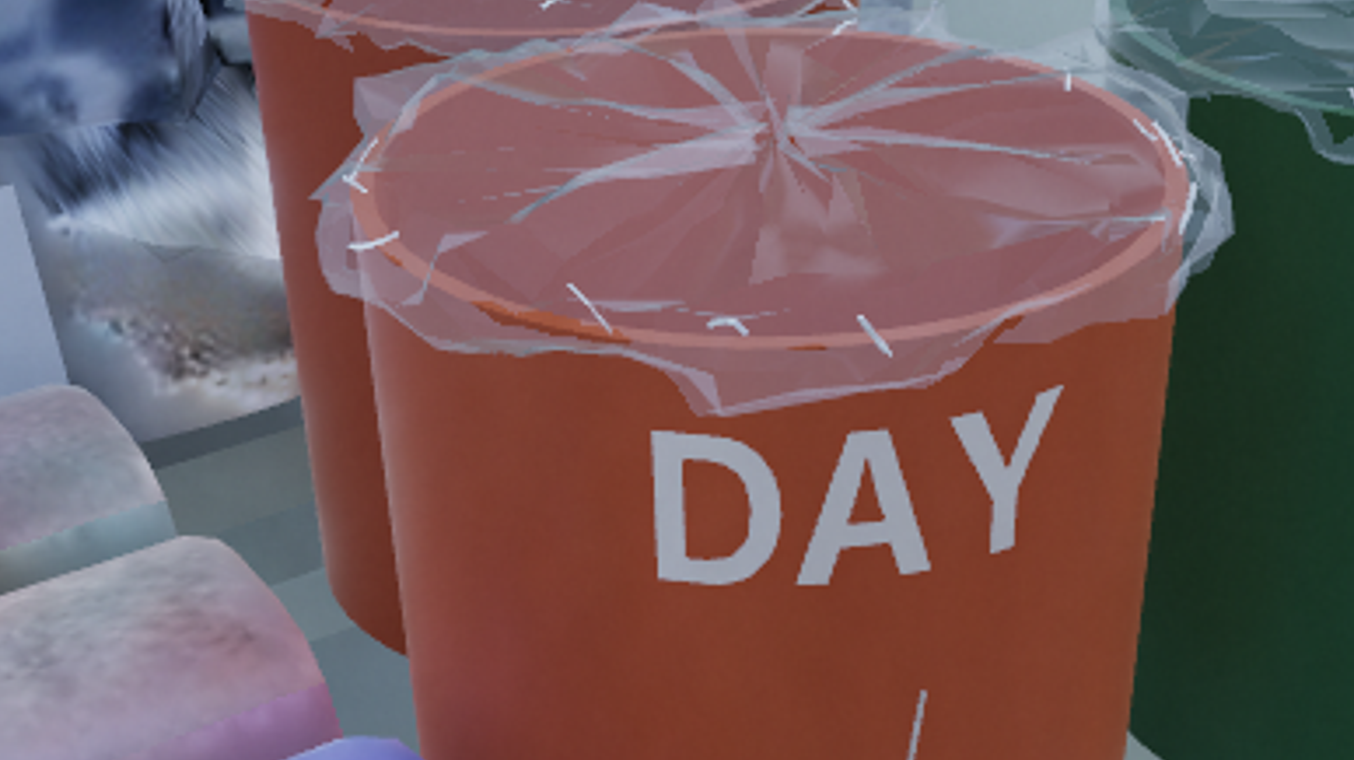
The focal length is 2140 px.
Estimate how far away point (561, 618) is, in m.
0.181
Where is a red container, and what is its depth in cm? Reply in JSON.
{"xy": [663, 583], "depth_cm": 17.5}
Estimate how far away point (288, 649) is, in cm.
21.5
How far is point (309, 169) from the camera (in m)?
0.252
